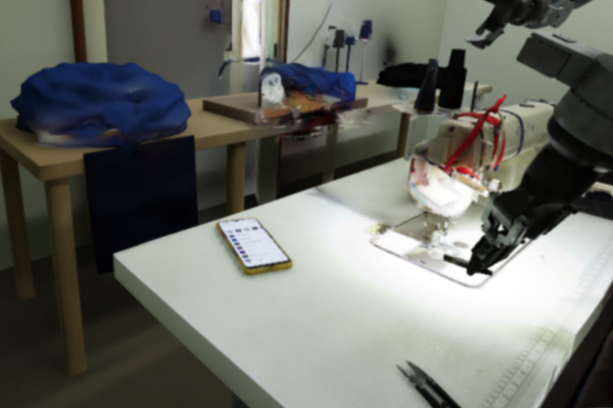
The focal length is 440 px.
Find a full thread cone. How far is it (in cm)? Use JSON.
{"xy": [455, 67], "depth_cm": 109.8}
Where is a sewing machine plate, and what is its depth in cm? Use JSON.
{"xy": [428, 260], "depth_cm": 69.8}
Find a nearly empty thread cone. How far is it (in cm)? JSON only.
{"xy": [424, 105], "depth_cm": 106.0}
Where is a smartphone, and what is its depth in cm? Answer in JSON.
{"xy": [260, 249], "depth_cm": 69.3}
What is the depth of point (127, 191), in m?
1.305
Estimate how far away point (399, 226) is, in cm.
81.2
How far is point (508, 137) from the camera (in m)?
0.722
